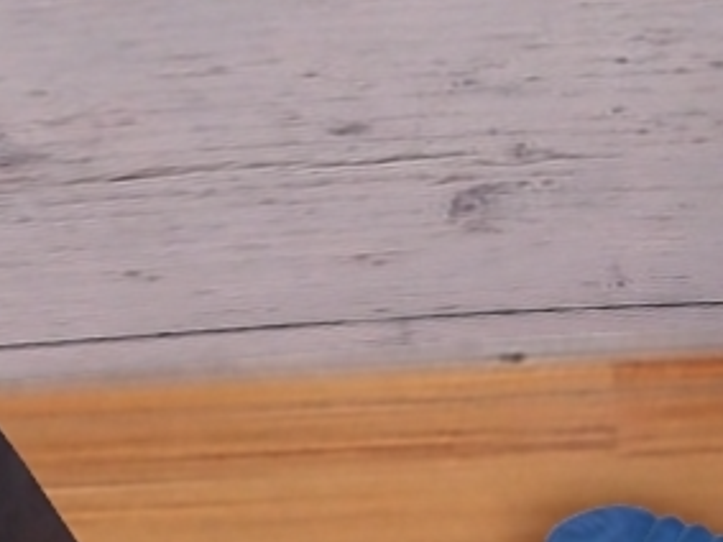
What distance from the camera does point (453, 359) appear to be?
32.9cm

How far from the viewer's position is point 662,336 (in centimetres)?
32.8

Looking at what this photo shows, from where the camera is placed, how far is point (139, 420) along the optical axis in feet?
1.078

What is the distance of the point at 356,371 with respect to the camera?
0.329m

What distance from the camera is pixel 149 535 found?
31.9 cm

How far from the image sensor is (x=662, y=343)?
12.87 inches

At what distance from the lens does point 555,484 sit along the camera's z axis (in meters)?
0.317

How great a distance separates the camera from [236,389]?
1.081ft
